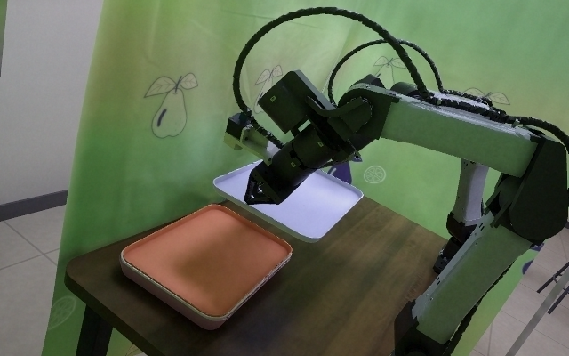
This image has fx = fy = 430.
Depth order question: does the orange tray seen at column 217, row 262 come after pixel column 49, row 67 going away from the camera? (yes/no)
No
How much distance separates the camera from the pink tray seen at column 138, row 279? In inches, please. Leave out the unit.
28.6
How far does the orange tray seen at column 217, row 262 sit from the pink tray seen at column 138, row 279? In inches, please. Leave out the unit.
6.0
Is pixel column 427, row 338 at less than 10 inches from the camera? (yes/no)
No
How far into the scene is pixel column 425, row 98, counting from the camera? In inches, please. Leave out the unit.
21.5
